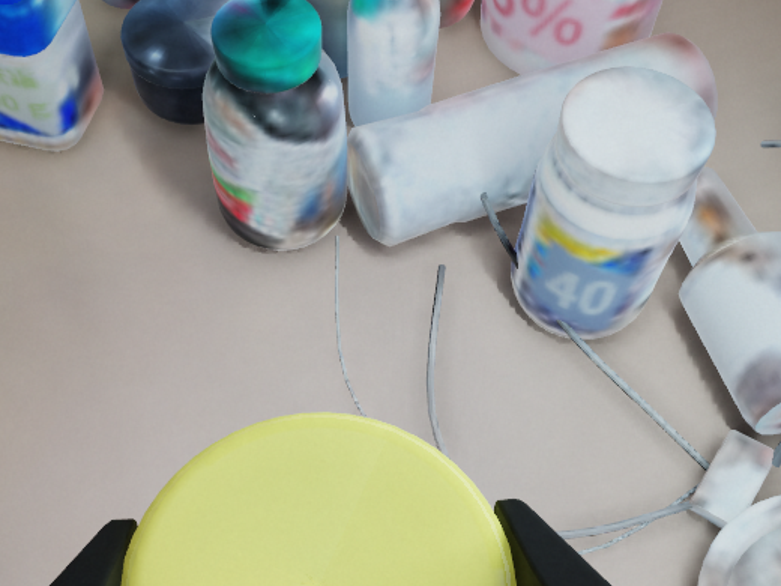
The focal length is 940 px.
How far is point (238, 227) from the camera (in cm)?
42.5
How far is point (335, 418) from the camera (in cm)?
10.5
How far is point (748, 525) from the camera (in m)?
0.351
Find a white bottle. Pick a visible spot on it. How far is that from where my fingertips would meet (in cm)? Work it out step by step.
Where the fingertips would meet: at (318, 548), depth ≈ 10.9 cm
White bottle: at (600, 266), depth ≈ 35.7 cm
Ahead = object depth - fingertip depth = 35.7 - 10.9 = 24.8 cm
Right of the fingertips ≈ 10.0 cm
Down from the fingertips ≈ -4.5 cm
Total distance = √(ahead² + right² + down²) = √(24.8² + 10.0² + (-4.5)²) = 27.1 cm
